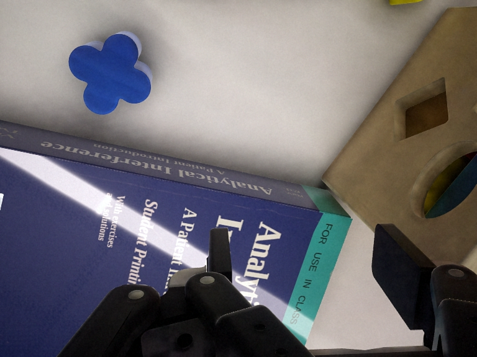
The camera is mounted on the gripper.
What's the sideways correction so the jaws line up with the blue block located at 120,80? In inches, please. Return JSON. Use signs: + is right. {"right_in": -3.2}
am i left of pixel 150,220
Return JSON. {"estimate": false}
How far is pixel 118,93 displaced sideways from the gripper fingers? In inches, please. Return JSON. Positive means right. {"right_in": -3.2}
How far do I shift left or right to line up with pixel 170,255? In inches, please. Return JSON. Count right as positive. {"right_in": -2.4}
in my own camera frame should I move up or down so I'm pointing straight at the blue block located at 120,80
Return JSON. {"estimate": "up"}
